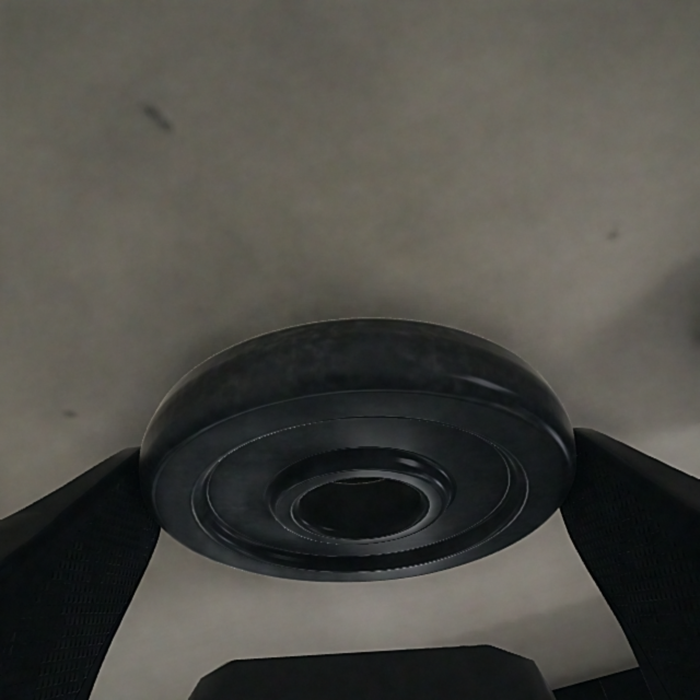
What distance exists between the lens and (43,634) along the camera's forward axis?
0.264 feet

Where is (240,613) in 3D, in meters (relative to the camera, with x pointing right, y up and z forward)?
(-0.036, -0.086, 0.177)

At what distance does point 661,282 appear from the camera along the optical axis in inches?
4.83

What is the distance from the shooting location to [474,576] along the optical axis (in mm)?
172

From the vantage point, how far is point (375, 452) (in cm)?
10.4

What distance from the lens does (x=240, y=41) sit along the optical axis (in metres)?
0.10

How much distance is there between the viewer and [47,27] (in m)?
0.09

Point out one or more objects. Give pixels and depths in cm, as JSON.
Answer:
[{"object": "black plate", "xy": [317, 397], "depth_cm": 8.6}]

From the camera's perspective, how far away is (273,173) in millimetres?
108

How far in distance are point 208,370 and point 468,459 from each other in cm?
5.4

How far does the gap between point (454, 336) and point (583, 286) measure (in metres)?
0.05

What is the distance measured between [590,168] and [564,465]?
0.06 m

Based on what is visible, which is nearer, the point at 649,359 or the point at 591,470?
the point at 591,470

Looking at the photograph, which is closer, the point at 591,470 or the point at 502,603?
the point at 591,470

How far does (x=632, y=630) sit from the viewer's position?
9.7 cm

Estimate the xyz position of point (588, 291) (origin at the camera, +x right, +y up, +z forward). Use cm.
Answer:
(5.4, 1.3, 12.3)

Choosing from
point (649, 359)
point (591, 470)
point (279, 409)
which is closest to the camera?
point (279, 409)

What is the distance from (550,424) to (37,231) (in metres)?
0.11
